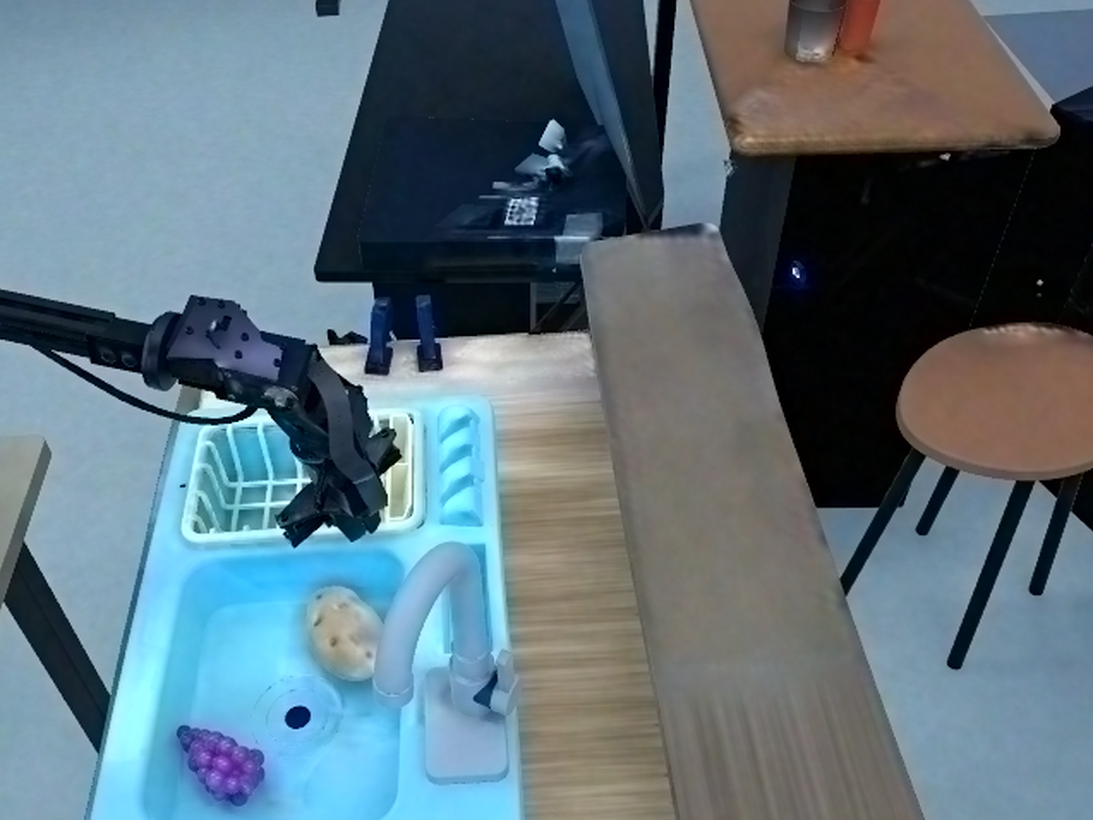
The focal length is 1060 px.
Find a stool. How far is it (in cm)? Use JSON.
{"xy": [1009, 383], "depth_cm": 140.7}
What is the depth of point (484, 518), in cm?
78.9
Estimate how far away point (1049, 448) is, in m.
1.323
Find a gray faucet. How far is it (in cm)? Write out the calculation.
Pixel: (457, 753)
Endpoints: (425, 726), (506, 724)
Apparent size = √((506 − 425)² + (726 − 724)²) = 81 px
Physical size ≈ 5.0 cm
Depth = focal length × physical size ÷ apparent size = 1060 × 5.0 ÷ 81 = 65.4 cm
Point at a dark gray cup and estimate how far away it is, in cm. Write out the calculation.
Pixel: (805, 24)
Endpoints: (785, 21), (841, 27)
Apparent size = √((841 − 785)² + (27 − 21)²) = 56 px
Physical size ≈ 7.5 cm
Depth = focal length × physical size ÷ apparent size = 1060 × 7.5 ÷ 56 = 142.0 cm
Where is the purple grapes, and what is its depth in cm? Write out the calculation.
Pixel: (222, 776)
Endpoints: (204, 789), (229, 736)
Apparent size = √((229 − 204)² + (789 − 736)²) = 59 px
Physical size ≈ 3.8 cm
Depth = focal length × physical size ÷ apparent size = 1060 × 3.8 ÷ 59 = 68.3 cm
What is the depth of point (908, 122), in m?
1.364
